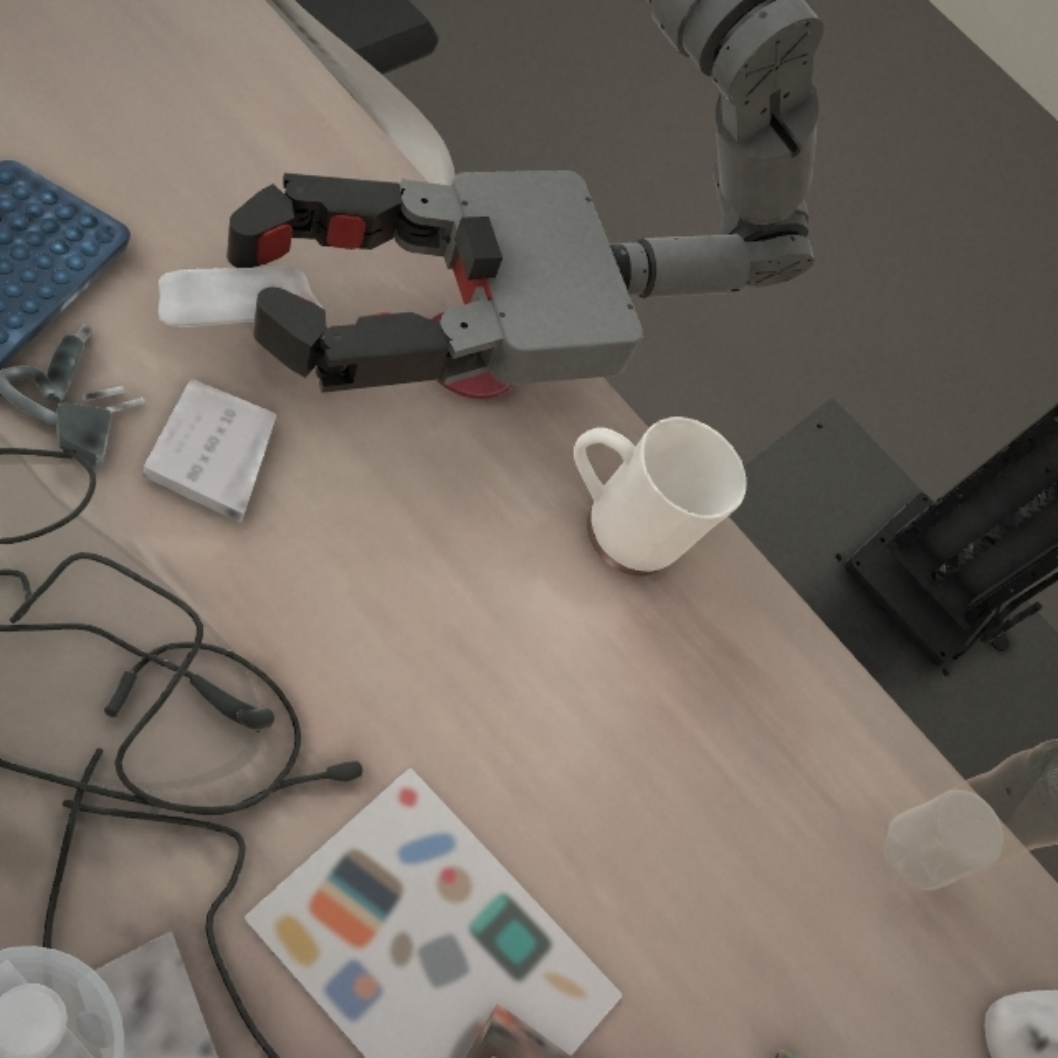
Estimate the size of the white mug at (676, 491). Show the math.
Physical size ≈ 12.5 cm
Edges: (590, 507), (745, 479)
Size in the image = √((745 − 590)² + (507 − 479)²) = 158 px
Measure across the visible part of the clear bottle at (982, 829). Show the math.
Physical size ≈ 6.1 cm
Edges: (964, 780), (996, 865)
Size in the image = √((996 − 964)² + (865 − 780)²) = 91 px
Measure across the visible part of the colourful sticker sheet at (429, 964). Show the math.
Physical size ≈ 14.7 cm
Edges: (350, 1039), (518, 882)
Size in the image = √((518 − 350)² + (1039 − 882)²) = 230 px
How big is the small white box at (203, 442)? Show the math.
Physical size ≈ 7.1 cm
Edges: (167, 425), (259, 469)
Size in the image = √((259 − 167)² + (469 − 425)²) = 102 px
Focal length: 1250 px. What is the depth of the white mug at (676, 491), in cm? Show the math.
Depth = focal length × physical size ÷ size in the image = 1250 × 12.5 ÷ 158 = 98.9 cm
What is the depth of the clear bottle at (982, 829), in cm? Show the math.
Depth = focal length × physical size ÷ size in the image = 1250 × 6.1 ÷ 91 = 83.8 cm
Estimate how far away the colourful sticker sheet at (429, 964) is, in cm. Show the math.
Depth = focal length × physical size ÷ size in the image = 1250 × 14.7 ÷ 230 = 79.9 cm
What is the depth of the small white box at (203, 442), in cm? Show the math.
Depth = focal length × physical size ÷ size in the image = 1250 × 7.1 ÷ 102 = 87.0 cm
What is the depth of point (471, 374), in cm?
94.4
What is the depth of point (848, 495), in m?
1.614
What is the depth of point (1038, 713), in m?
1.549
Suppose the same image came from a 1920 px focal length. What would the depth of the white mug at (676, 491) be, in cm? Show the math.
Depth = focal length × physical size ÷ size in the image = 1920 × 12.5 ÷ 158 = 151.9 cm
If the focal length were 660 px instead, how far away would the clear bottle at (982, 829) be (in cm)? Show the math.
Depth = focal length × physical size ÷ size in the image = 660 × 6.1 ÷ 91 = 44.2 cm
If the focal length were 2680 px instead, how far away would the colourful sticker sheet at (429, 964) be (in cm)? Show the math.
Depth = focal length × physical size ÷ size in the image = 2680 × 14.7 ÷ 230 = 171.3 cm
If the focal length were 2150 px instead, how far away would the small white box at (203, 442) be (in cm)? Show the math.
Depth = focal length × physical size ÷ size in the image = 2150 × 7.1 ÷ 102 = 149.7 cm
